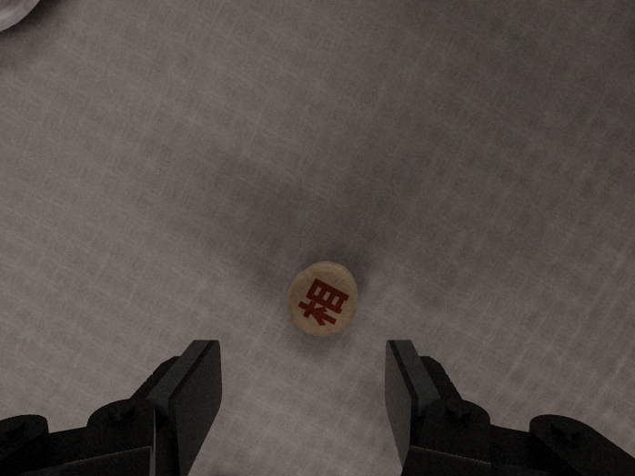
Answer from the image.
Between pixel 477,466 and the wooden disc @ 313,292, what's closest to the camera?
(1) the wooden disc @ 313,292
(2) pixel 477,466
(2) pixel 477,466
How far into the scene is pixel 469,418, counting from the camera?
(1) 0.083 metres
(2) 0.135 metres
(1) 0.083 metres
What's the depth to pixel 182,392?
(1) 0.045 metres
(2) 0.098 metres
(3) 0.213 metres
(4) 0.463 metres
(2) 0.098 metres
